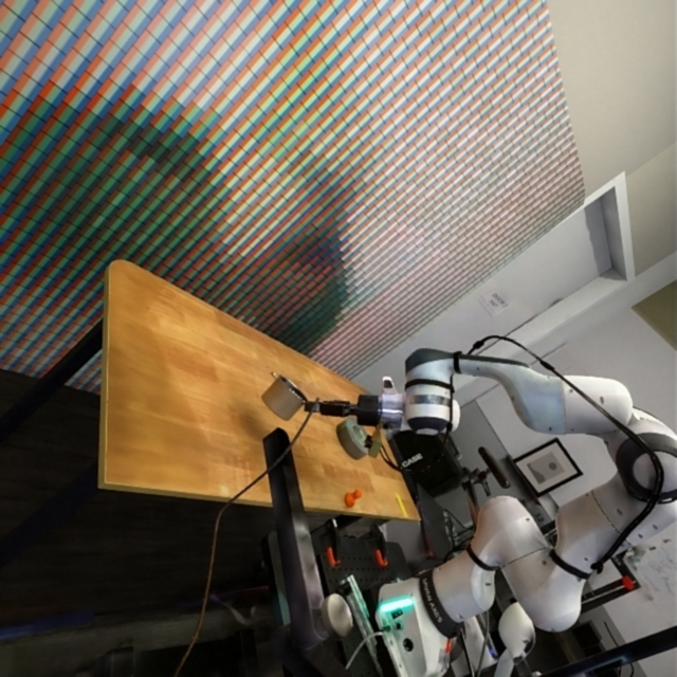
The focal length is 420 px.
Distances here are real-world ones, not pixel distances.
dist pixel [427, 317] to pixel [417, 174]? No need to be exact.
3 feet
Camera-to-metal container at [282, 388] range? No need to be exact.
3 feet
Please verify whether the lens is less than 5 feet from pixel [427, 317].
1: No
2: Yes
1
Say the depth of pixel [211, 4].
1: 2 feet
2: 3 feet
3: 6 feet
2
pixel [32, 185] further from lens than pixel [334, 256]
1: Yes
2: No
2
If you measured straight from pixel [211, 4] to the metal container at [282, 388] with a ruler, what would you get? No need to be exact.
3 feet
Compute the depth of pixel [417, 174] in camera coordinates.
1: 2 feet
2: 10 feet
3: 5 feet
3
